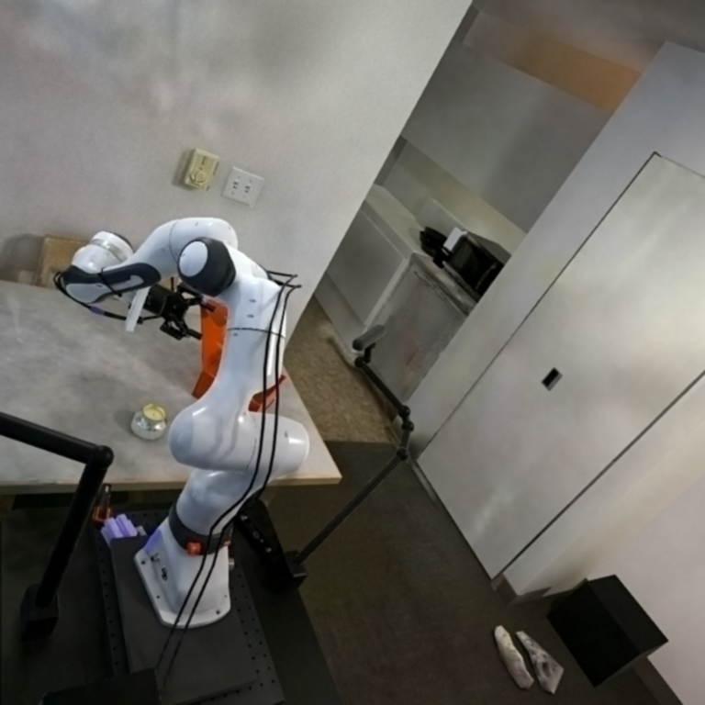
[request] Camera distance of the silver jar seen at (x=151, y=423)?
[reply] 1.35 metres
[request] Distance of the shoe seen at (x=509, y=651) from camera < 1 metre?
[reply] No
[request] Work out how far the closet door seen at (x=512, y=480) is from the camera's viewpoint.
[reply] 2.73 metres
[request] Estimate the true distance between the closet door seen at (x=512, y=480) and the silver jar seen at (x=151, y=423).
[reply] 1.96 metres
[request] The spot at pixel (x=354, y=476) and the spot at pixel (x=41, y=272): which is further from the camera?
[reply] The spot at pixel (x=354, y=476)
